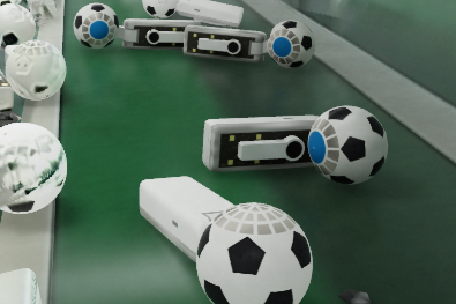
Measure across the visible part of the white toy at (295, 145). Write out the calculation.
True size ≈ 14.8 cm
Opposite edges: (203, 145), (387, 145)
Size in pixels = 387 − 203 = 184 px
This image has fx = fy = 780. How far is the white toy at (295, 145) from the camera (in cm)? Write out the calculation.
Depth = focal length × true size ÷ size in pixels = 780 × 14.8 ÷ 184 = 62.7 cm
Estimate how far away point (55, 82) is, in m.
0.810
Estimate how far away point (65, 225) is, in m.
0.537
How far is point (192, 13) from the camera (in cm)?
131.9
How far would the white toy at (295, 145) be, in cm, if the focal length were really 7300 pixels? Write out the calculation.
Depth = focal length × true size ÷ size in pixels = 7300 × 14.8 ÷ 184 = 587.2 cm
